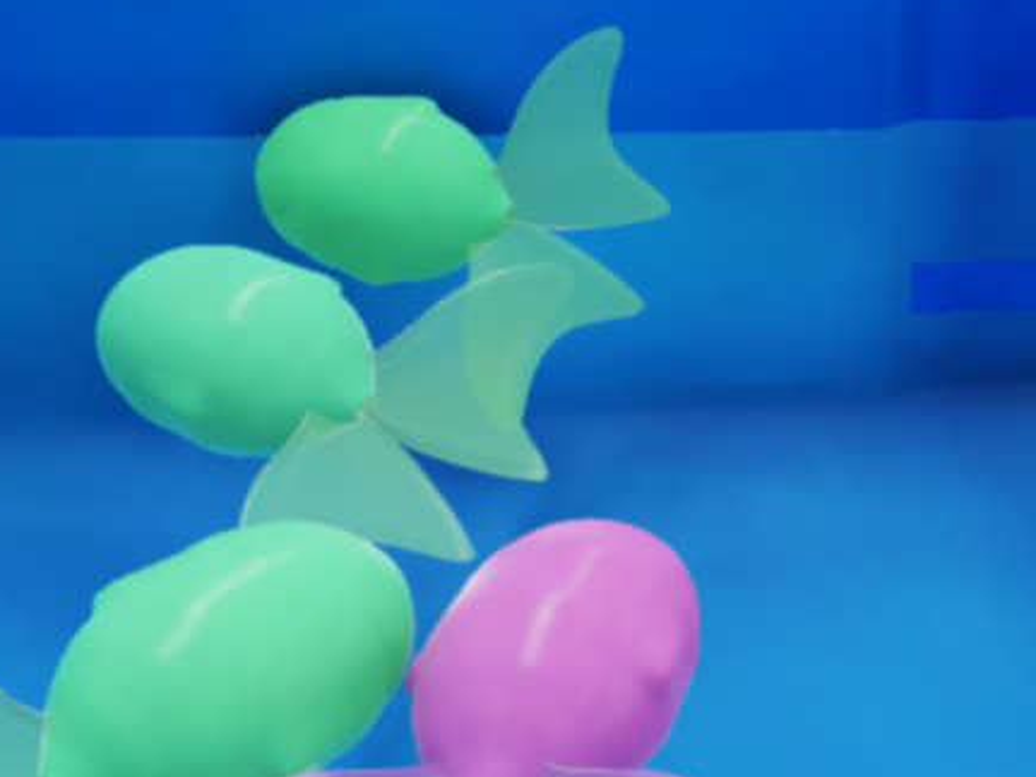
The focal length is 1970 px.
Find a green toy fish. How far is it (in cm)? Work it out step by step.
Location: (320, 414)
Edges: (120, 392), (516, 413)
Apparent size = sqrt((516 - 120)**2 + (413 - 392)**2) = 397 px
Real size ~ 3.1 cm
Depth = focal length * real size / apparent size = 1970 * 3.1 / 397 = 15.4 cm
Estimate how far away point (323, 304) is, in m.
0.156
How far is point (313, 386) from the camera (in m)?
0.152
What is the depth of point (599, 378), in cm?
21.0
